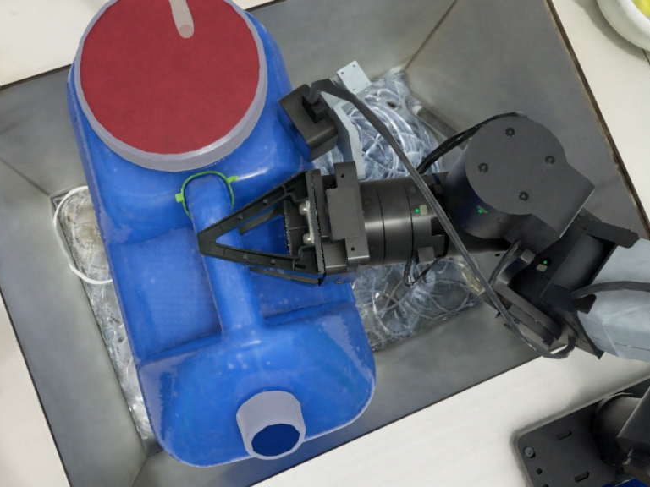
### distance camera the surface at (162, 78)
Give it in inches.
21.0

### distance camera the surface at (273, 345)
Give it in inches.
20.1

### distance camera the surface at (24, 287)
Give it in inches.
31.0

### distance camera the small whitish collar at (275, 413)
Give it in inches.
20.1

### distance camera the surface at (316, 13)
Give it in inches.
33.6

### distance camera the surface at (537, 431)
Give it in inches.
29.2

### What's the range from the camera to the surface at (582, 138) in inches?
33.8

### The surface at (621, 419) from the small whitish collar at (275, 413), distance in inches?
13.7

